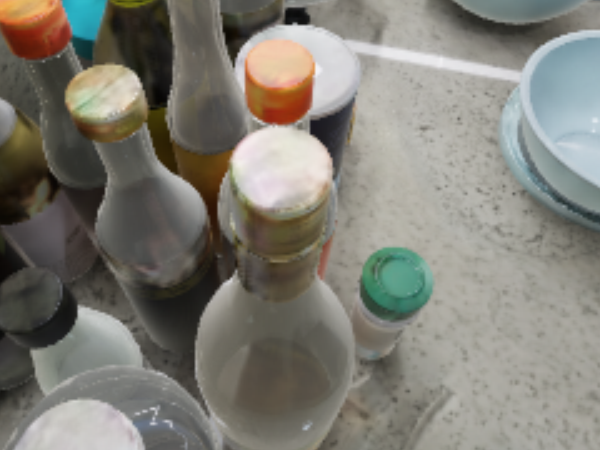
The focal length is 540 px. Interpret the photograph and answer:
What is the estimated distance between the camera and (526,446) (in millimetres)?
390

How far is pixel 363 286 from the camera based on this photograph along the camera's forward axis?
1.046 feet

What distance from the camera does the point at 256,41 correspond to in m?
0.376

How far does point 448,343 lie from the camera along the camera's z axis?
1.383 ft

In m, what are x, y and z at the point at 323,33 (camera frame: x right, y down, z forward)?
(0.017, -0.139, 0.384)

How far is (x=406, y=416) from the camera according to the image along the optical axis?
395mm

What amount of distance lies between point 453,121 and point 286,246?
0.418 metres

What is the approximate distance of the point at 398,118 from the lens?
0.526 meters

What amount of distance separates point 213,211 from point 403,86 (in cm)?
27.2

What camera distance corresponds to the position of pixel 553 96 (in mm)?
505

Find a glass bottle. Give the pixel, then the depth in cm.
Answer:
[253, 346], 22.0 cm

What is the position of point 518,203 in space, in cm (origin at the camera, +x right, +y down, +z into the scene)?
(19.0, -2.1, 48.5)

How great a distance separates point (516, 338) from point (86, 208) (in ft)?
1.061

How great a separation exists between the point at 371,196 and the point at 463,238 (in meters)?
0.084

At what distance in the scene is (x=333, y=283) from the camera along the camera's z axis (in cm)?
44.0
